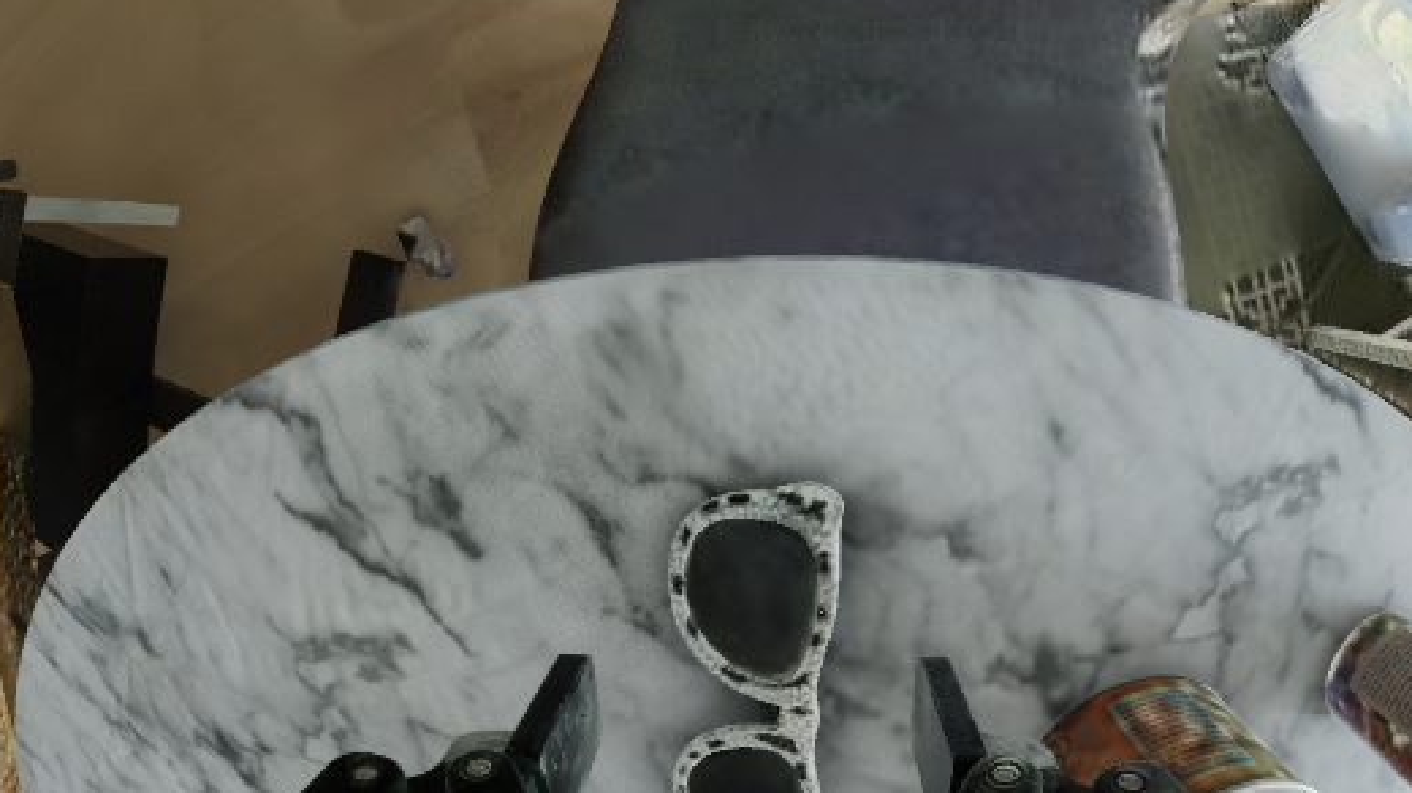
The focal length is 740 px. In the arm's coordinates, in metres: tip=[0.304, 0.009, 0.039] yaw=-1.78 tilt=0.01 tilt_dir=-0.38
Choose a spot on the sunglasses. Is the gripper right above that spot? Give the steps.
Sunglasses: pixel (729, 577)
Going straight down, the gripper lands at: (754, 623)
Gap right in the image ~ -0.006 m
Gap up in the image ~ 0.011 m
Image right, in the arm's axes = (cos(yaw), sin(yaw)) = (cos(-1.78), sin(-1.78)) = (-0.208, -0.978)
Image up, in the arm's axes = (-sin(yaw), cos(yaw)) = (0.978, -0.208)
Move = gap right * image right + gap up * image up = -0.006 * (-0.208, -0.978) + 0.011 * (0.978, -0.208) = (0.012, 0.004) m
Target = tip + move = (0.304, 0.009) + (0.012, 0.004) = (0.316, 0.013) m
Length of the move = sqrt(0.012**2 + 0.004**2) = 0.013 m
Lined up (within 0.02 m)? 0.013 < 0.02, so yes
